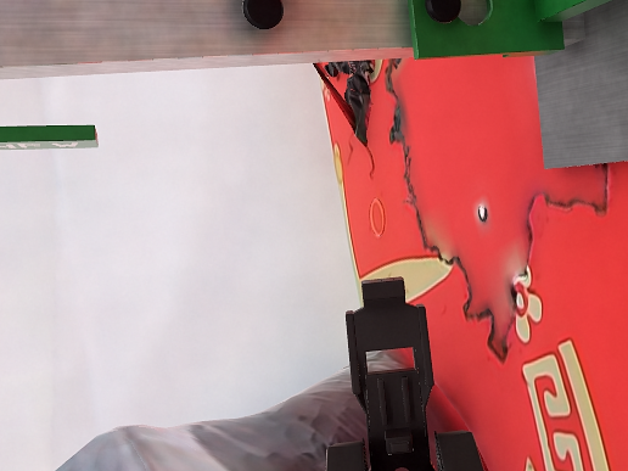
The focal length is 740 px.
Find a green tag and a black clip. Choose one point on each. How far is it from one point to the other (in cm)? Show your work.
Green tag: at (79, 134), depth ≈ 23.8 cm
Black clip: at (386, 401), depth ≈ 17.1 cm
Gap across the image ≈ 12.1 cm
Depth gap = 23.8 - 17.1 = 6.7 cm
Total distance = √(gap across the image² + depth gap²) = √(12.1² + 6.7²) = 13.8 cm
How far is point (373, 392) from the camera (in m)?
0.171
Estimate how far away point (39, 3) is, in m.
0.236
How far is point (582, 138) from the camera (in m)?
0.312
